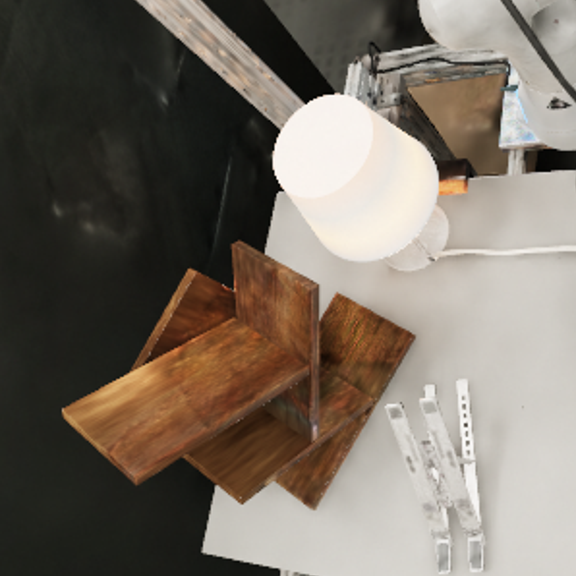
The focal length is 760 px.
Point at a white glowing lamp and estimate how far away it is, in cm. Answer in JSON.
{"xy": [337, 176], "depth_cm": 90.2}
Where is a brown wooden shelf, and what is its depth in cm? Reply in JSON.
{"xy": [242, 350], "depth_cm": 95.1}
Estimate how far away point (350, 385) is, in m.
1.11
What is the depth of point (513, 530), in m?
0.98
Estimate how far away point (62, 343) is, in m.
1.11
